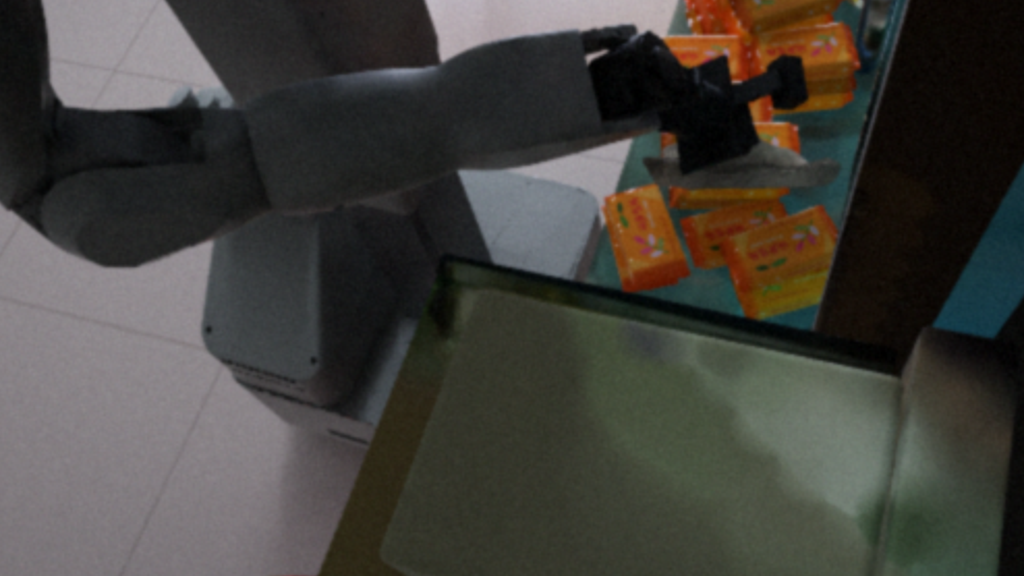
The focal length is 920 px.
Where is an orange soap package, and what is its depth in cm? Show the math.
Pixel: (635, 222)
Endpoints: (631, 188), (662, 283)
Apparent span = sqrt((662 - 631)^2 + (283 - 188)^2) = 100 px
Actual span: about 12.1 cm
Depth = focal length * actual span / apparent span = 920 * 12.1 / 100 = 111.3 cm
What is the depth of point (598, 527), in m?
0.612
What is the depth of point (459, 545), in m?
0.619
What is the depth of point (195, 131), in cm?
74.0
